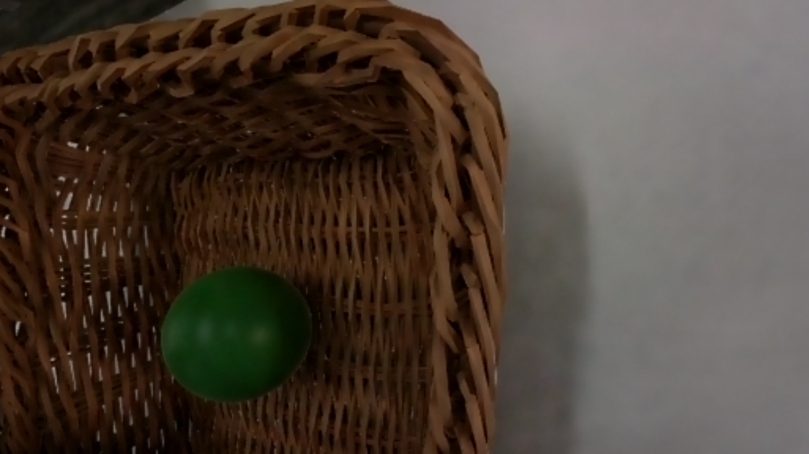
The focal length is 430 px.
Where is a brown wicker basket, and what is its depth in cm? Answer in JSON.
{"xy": [320, 81], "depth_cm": 9.8}
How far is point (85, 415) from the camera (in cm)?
17.4
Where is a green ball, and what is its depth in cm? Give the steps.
Location: (251, 338)
Edge pixels: (236, 266), (236, 401)
Size in the image = 401 - 266 = 135 px
Actual size ≈ 4.1 cm
Distance from the camera = focal length · actual size / size in the image = 430 · 4.1 / 135 = 13.1 cm
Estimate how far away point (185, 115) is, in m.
0.137
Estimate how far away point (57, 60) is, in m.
0.124
